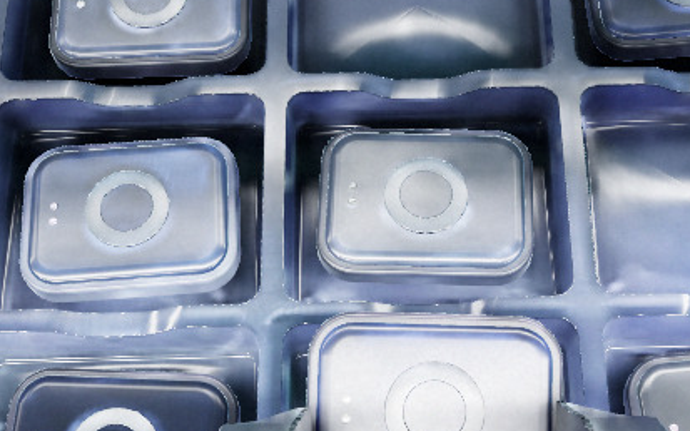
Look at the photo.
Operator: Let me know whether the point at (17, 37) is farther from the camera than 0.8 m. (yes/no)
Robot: No.
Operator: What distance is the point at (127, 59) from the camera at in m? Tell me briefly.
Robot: Maybe 0.303 m.
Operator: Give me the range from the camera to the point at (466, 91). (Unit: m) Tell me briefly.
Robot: Looks like 0.293 m.
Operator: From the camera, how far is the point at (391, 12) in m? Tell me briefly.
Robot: It's roughly 0.316 m from the lens.
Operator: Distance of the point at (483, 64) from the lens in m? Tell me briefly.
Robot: Estimated at 0.310 m.
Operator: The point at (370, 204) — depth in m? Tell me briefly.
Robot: 0.281 m from the camera.
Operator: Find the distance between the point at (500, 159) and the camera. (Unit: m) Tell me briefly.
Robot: Depth: 0.284 m.
